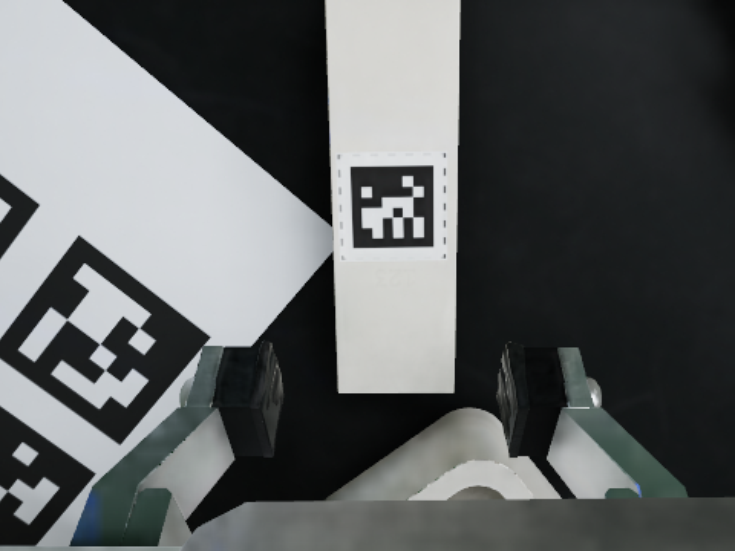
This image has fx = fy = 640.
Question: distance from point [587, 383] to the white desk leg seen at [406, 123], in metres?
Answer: 0.070 m

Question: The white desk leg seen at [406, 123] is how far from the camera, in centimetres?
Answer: 14.8 cm

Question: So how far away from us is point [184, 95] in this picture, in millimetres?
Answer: 179 mm

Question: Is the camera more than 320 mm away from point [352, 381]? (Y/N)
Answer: N

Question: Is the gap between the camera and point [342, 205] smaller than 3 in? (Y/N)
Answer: N

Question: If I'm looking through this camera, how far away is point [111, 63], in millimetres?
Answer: 178 mm

